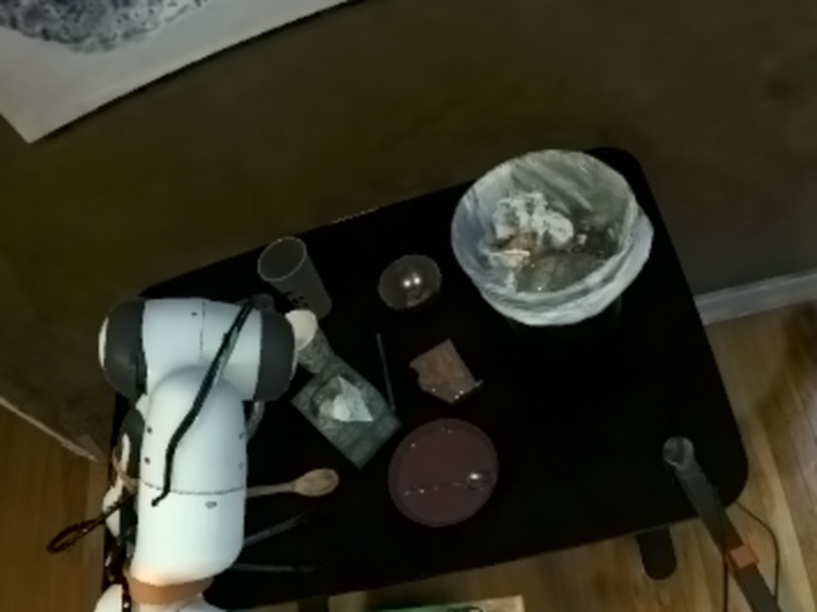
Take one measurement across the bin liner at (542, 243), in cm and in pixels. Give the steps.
Real size ~ 28.2 cm
Edges: (485, 301), (616, 170)
Apparent size = sqrt((616 - 485)**2 + (301 - 170)**2) = 185 px
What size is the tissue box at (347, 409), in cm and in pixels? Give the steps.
Real size ~ 16.2 cm
Edges: (315, 377), (382, 444)
Apparent size = sqrt((382 - 315)**2 + (444 - 377)**2) = 95 px
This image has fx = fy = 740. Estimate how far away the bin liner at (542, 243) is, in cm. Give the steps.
Distance = focal length * real size / apparent size = 740 * 28.2 / 185 = 112.8 cm
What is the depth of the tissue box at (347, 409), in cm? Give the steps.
Distance = focal length * real size / apparent size = 740 * 16.2 / 95 = 126.2 cm
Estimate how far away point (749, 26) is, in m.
1.177
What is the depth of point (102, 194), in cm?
137.5
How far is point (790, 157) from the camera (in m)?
1.498
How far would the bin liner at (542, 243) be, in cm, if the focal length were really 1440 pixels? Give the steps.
Distance = focal length * real size / apparent size = 1440 * 28.2 / 185 = 219.5 cm
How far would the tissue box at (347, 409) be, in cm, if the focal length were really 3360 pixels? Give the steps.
Distance = focal length * real size / apparent size = 3360 * 16.2 / 95 = 573.0 cm
